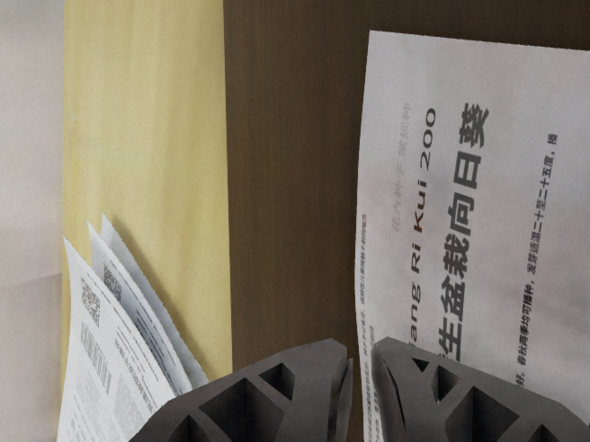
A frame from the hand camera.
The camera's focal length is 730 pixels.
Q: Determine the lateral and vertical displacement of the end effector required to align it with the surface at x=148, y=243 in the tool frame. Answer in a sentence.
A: Shift 3.5 inches left and 1.5 inches down.
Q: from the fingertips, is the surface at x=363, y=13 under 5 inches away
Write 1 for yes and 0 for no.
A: 1
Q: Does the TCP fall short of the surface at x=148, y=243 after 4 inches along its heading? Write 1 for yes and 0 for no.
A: 1
